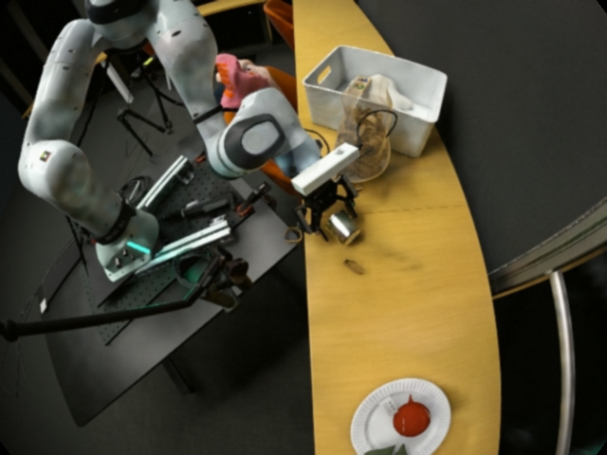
(1) Does pixel (234,271) appear closer to the camera than pixel (474,60) in this picture?
Solution: Yep.
(2) Compare the depth of pixel (445,166) and the metal cup at pixel (338,229). Which is farther?
Solution: pixel (445,166)
(3) What's the camera depth reading for pixel (436,334) in millimeters?
Solution: 486
(4) what depth is pixel (312,155) at
(Unit: millimeters)
Solution: 475
(5) Depth estimate for pixel (307,351), please. (Unit: millimeters)
Solution: 1170
(6) For the log: distance between the metal cup at pixel (338,229) and pixel (445,166) in millimeters?
Solution: 405
